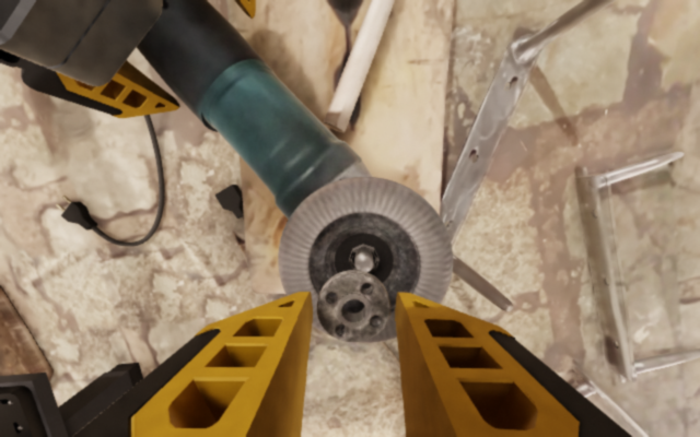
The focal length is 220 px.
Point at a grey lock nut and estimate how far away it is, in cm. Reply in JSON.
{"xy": [359, 321], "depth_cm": 9.3}
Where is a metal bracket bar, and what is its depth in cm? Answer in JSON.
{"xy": [489, 114], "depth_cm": 31.8}
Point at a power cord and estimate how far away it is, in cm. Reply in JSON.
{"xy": [78, 212], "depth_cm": 34.7}
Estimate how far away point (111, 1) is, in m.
0.064
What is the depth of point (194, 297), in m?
0.377
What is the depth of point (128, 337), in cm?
39.1
